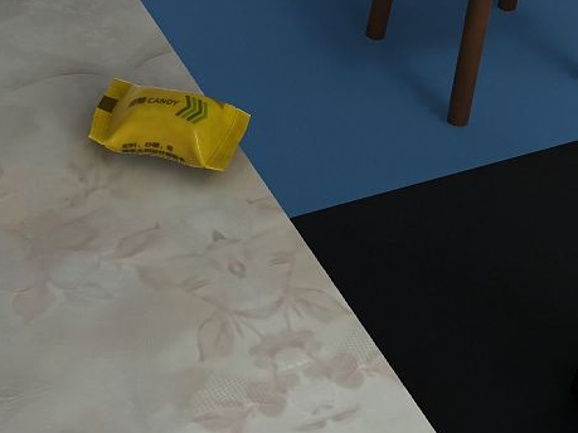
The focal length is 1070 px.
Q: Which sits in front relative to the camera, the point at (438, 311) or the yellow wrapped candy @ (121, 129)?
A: the yellow wrapped candy @ (121, 129)
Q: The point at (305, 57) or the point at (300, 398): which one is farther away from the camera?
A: the point at (305, 57)
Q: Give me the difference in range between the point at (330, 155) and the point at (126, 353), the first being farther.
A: 1.015 metres
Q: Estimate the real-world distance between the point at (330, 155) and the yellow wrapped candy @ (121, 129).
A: 0.969 metres
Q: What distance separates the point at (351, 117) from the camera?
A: 1.353 metres
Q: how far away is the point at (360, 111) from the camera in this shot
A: 1.364 metres
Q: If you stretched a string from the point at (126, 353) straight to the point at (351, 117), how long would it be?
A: 1.093 metres
